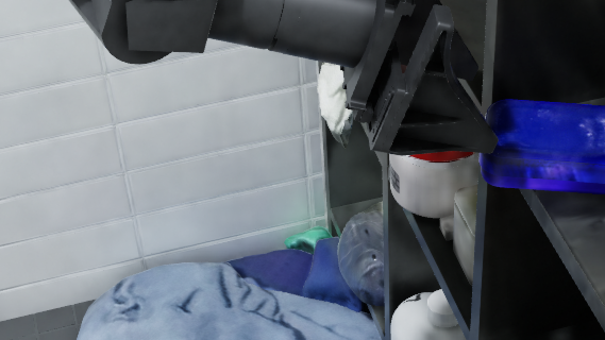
From the camera, how far is the spot at x=523, y=190? 86.7 cm.
Along the viewing direction, how far away is the blue container seen at x=594, y=137? 83.7 cm.
How far back from the lens is the spot at x=105, y=257? 161.0 cm.
Compute the depth of the spot at x=259, y=122 in camera coordinates. 153.8 cm.
Now find how far the spot at x=105, y=257 is from the blue container seen at x=594, y=137. 90.4 cm.
